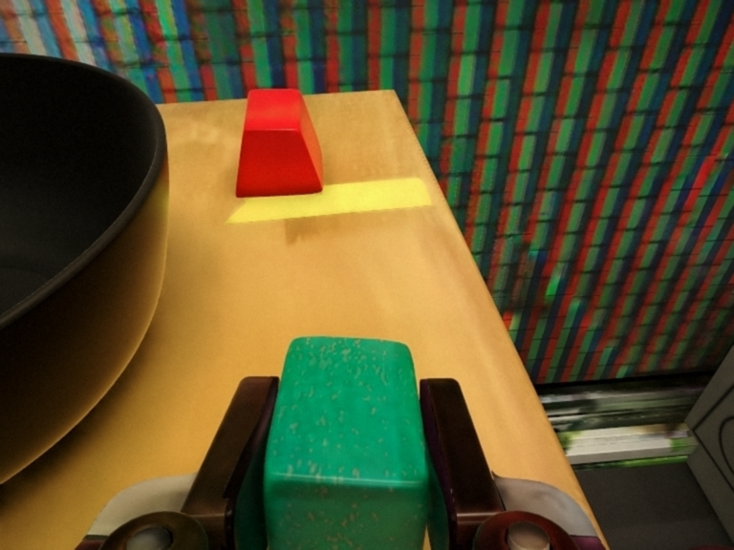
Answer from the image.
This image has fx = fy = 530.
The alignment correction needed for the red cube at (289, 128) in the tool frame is 2.9 centimeters to the left and 5.0 centimeters up.
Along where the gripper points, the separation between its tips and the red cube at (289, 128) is 13.8 centimeters.
